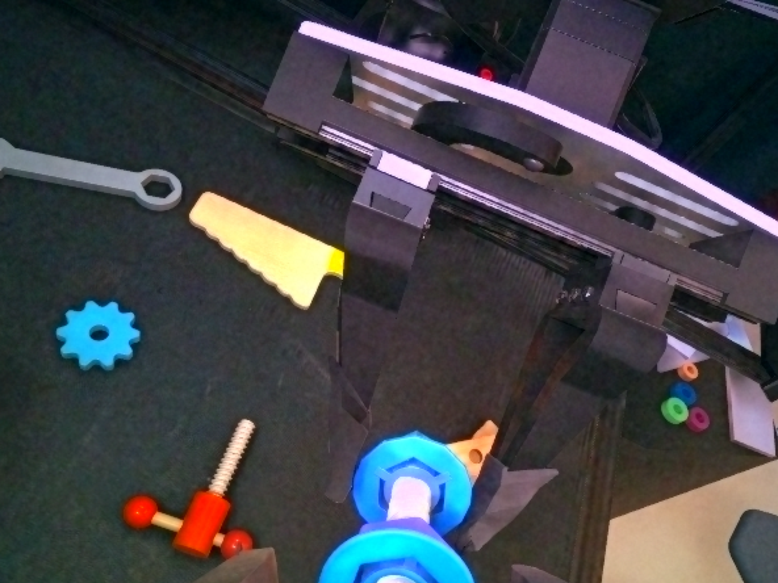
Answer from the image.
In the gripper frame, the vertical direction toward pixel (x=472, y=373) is down.
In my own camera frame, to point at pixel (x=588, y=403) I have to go up.
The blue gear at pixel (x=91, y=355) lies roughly 37.2 centimetres from the fingertips.
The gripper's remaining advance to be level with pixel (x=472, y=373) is 41.1 centimetres.
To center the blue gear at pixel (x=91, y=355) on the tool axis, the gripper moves 22.6 centimetres to the left and 2.0 centimetres down.
